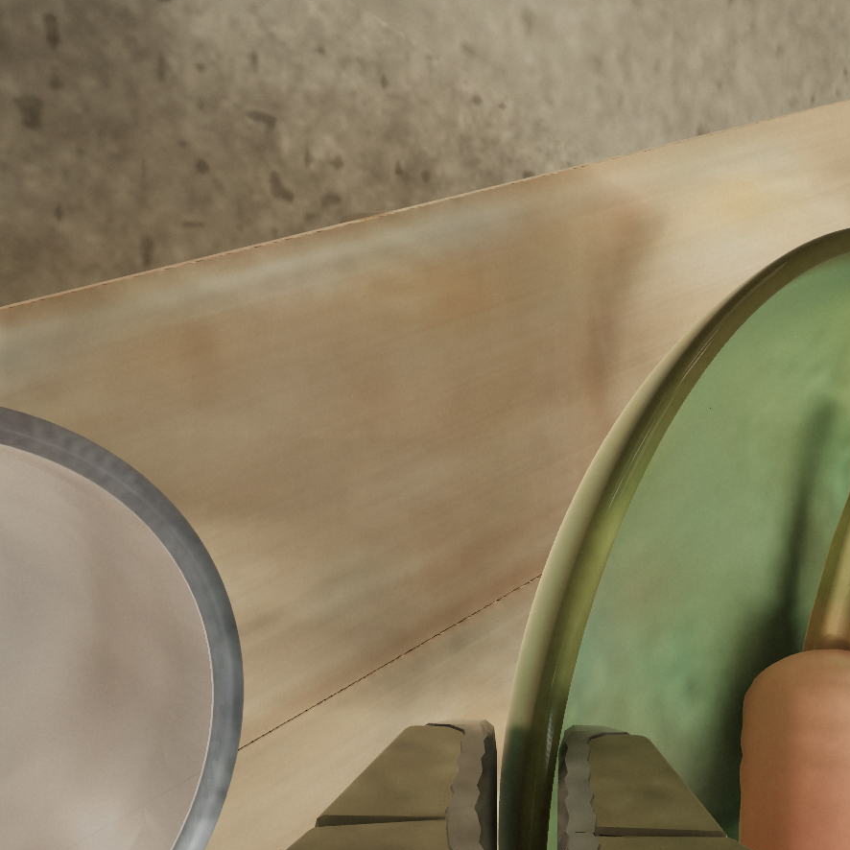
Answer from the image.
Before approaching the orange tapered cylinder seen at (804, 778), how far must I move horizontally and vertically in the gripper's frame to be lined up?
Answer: 58 mm to the right, then 14 mm down
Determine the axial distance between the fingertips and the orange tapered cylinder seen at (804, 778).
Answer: 27 mm
